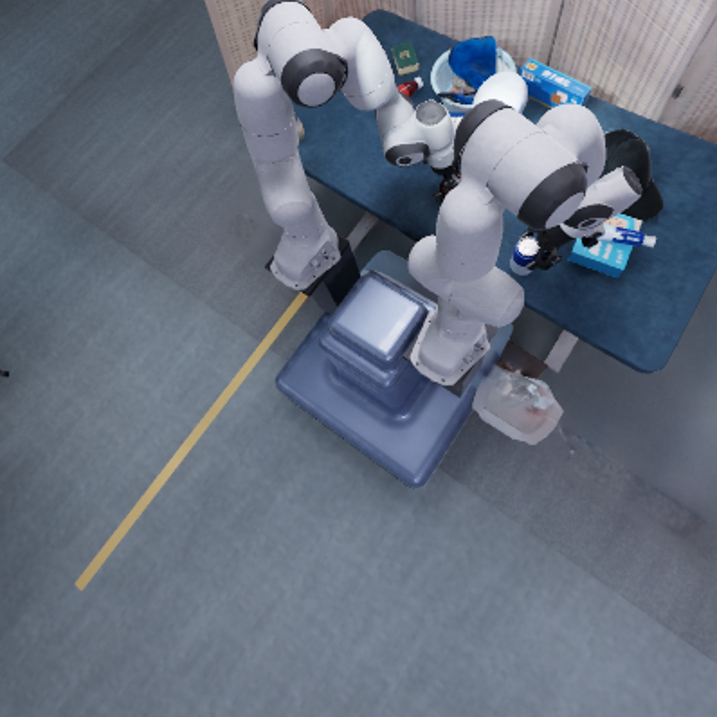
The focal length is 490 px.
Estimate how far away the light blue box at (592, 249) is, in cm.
124.2
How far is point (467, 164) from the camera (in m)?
0.727
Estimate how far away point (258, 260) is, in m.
2.373
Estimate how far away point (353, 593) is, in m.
1.818
